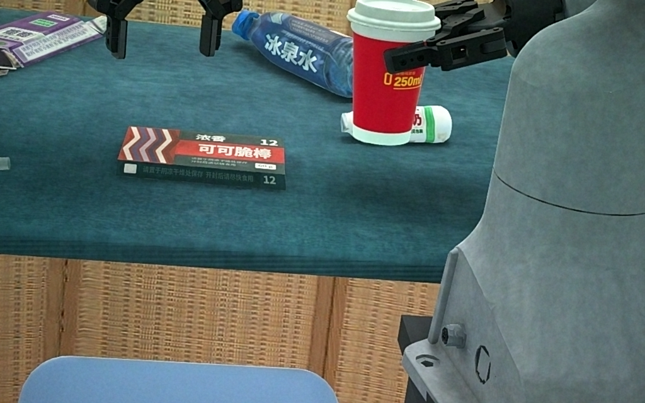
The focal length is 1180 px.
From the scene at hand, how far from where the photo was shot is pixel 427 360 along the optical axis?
31.01 inches

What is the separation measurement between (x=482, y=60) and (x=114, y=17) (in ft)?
1.112

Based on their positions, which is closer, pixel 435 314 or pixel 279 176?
pixel 435 314

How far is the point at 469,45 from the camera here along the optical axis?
1.029 meters

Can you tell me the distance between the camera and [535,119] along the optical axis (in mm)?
704

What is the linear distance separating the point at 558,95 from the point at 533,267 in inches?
4.11

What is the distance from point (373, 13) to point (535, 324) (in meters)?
0.439

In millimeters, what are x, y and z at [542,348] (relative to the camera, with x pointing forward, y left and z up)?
(683, -127, -85)

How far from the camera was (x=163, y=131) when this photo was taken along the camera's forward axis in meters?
1.164

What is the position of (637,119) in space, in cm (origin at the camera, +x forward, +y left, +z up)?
(68.4, -18.2, 4.7)

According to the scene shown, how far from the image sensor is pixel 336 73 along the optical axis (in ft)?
4.511

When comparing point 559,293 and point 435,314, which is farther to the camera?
point 435,314

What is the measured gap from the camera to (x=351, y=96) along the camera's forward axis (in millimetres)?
1389

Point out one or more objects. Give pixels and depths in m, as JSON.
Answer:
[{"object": "purple carton box", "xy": [28, 45], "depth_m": 1.381}, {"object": "blue plastic bottle", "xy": [287, 32], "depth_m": 1.447}]

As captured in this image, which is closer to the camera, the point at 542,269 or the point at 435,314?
the point at 542,269

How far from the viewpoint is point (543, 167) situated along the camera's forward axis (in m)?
0.706

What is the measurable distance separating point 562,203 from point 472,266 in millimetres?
77

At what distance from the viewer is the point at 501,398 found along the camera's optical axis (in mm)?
704
